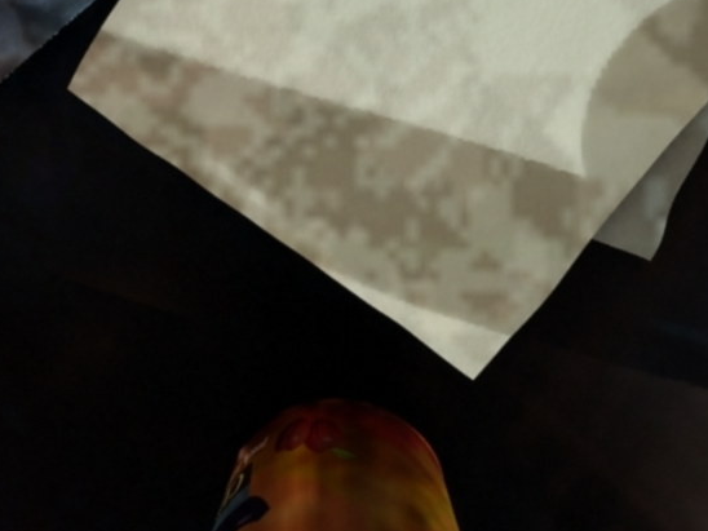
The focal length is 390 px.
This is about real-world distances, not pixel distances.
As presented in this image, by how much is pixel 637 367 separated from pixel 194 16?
0.194 metres

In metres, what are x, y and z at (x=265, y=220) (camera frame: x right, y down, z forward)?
(-0.030, -0.017, 0.127)

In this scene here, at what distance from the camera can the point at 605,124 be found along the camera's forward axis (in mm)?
118

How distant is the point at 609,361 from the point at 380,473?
94 mm

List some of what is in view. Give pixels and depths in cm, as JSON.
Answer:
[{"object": "paper towel", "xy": [354, 104], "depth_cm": 11.6}]

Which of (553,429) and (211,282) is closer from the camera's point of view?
(211,282)

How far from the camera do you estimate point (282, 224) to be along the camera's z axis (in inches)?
5.04

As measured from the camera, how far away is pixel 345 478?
118 mm

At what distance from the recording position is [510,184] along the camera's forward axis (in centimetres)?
12.4

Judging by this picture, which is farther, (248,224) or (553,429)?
(553,429)

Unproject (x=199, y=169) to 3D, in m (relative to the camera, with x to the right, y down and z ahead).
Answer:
(-0.051, -0.033, 0.121)

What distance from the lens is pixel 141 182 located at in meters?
0.125

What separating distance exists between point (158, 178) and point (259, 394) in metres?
0.086

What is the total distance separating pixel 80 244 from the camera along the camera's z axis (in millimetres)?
131

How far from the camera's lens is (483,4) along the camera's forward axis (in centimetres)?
10.6

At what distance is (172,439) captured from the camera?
0.510 feet

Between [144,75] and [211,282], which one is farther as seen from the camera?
[211,282]

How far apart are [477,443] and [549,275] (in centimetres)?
7.1
